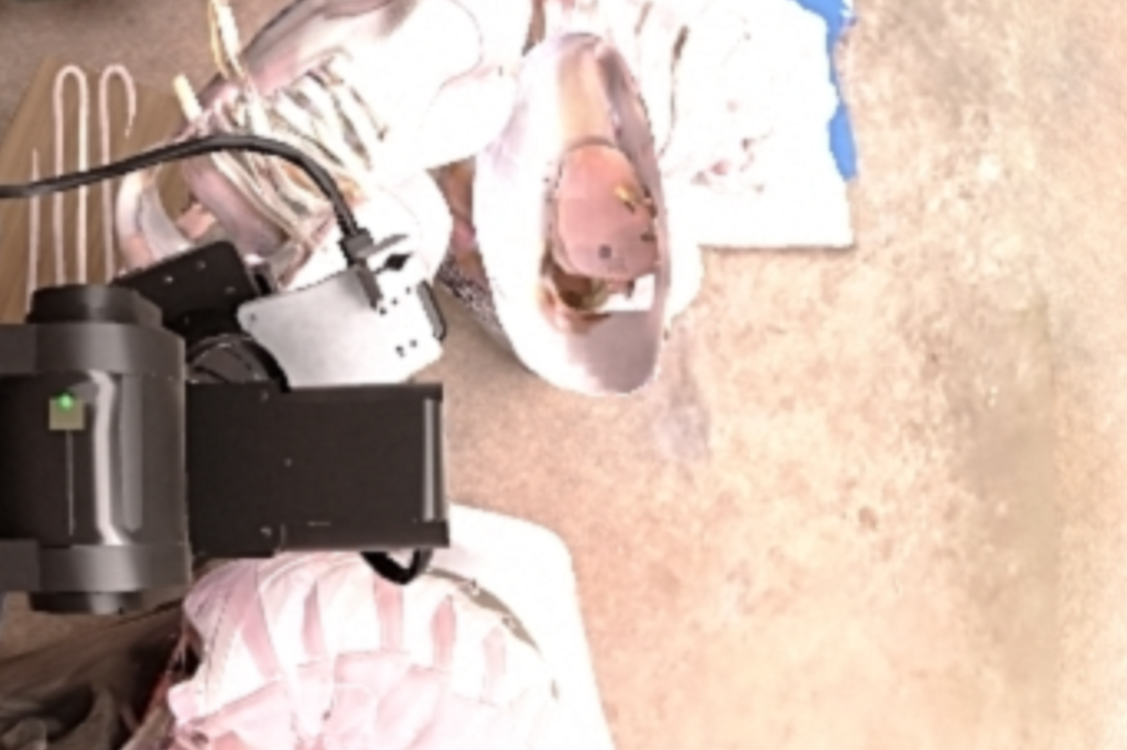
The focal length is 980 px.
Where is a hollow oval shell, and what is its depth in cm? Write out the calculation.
Pixel: (583, 100)
Endpoints: (538, 43), (608, 395)
Apparent span = sqrt((608 - 538)^2 + (395 - 43)^2) = 359 px
True span ≈ 26.1 cm
Distance from the camera = focal length * true span / apparent span = 980 * 26.1 / 359 = 71.2 cm
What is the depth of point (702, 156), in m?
1.076
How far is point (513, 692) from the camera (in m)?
0.628
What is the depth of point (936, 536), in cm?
123.3
